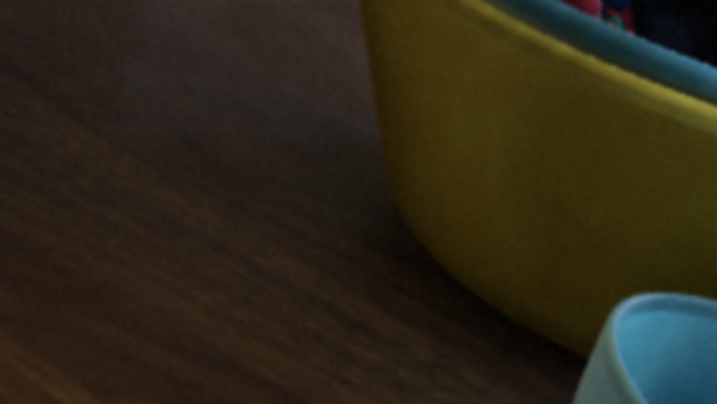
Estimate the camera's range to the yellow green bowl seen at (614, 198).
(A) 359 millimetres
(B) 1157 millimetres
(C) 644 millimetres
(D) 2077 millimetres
(A) 359 millimetres
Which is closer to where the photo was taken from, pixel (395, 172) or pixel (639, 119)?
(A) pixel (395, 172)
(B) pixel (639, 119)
(B) pixel (639, 119)
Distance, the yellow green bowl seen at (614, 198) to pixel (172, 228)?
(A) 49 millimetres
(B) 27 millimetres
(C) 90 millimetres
(C) 90 millimetres
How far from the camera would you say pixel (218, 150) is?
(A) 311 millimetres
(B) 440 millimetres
(B) 440 millimetres
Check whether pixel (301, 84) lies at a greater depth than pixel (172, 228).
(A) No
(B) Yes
(B) Yes
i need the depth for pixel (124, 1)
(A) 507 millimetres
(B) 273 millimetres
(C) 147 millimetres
(A) 507 millimetres
